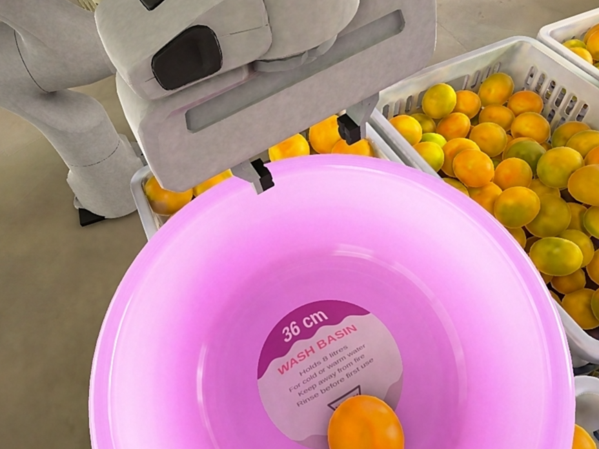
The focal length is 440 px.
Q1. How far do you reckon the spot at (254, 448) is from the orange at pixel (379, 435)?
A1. Roughly 124 mm

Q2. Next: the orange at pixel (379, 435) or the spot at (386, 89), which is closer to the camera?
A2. The orange at pixel (379, 435)

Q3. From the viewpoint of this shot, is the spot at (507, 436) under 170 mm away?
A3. No

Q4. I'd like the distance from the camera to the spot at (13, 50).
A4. Roughly 643 mm

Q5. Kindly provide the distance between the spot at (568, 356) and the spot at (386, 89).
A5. Roughly 507 mm

